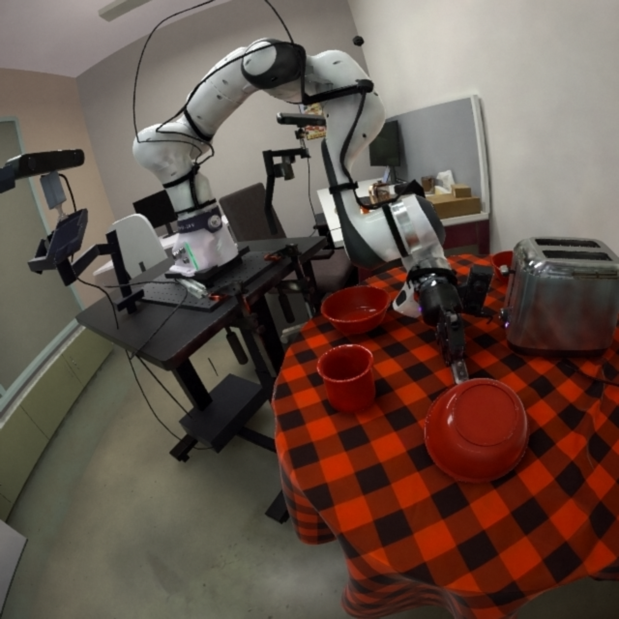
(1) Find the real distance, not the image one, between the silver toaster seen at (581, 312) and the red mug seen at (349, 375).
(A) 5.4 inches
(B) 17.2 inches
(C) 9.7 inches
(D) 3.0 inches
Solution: B
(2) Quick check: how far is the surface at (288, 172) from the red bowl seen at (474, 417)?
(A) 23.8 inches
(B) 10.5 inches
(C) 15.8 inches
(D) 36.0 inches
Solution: D
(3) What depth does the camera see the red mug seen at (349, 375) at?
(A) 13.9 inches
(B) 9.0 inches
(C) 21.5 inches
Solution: C
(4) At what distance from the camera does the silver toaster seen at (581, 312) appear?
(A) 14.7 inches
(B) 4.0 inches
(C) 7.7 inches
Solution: A
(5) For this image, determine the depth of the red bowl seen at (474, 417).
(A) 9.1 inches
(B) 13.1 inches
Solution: B
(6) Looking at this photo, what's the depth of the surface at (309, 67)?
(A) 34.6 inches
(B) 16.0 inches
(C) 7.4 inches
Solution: B
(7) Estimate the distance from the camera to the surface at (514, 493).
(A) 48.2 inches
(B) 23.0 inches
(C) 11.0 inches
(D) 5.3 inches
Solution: C
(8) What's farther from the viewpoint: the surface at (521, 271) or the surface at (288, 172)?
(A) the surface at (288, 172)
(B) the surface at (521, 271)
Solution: A
